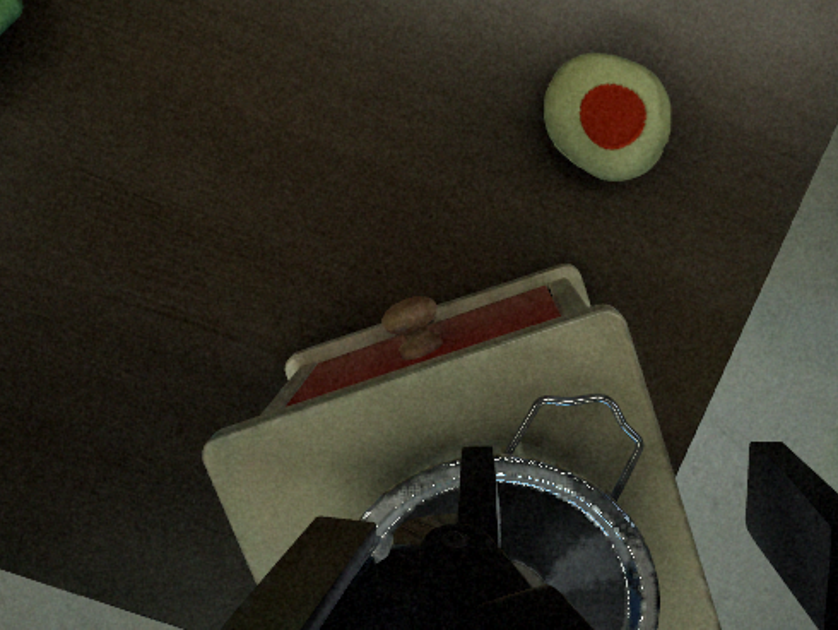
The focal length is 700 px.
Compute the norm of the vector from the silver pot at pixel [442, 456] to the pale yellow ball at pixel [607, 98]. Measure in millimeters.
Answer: I get 157 millimeters.
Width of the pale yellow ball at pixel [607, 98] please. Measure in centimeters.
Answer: It measures about 5.5 centimeters.
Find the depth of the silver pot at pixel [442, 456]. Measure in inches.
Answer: It's about 8.7 inches away.
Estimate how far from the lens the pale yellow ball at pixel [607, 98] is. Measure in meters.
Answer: Maybe 0.283 meters.
